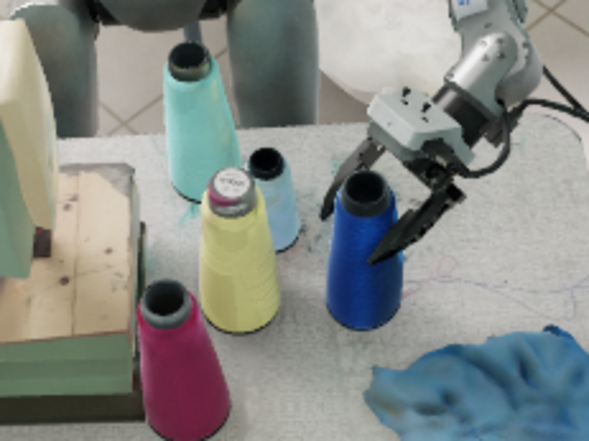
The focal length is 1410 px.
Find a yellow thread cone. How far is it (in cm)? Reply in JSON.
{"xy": [230, 245], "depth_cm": 110.0}
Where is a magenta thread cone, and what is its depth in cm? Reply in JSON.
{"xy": [184, 368], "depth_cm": 105.9}
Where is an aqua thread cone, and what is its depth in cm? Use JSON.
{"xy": [202, 105], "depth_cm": 118.5}
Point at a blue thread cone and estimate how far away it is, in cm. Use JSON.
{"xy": [353, 294], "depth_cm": 112.1}
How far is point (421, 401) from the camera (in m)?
1.128
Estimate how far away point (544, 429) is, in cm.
111.4
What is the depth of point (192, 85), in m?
1.168
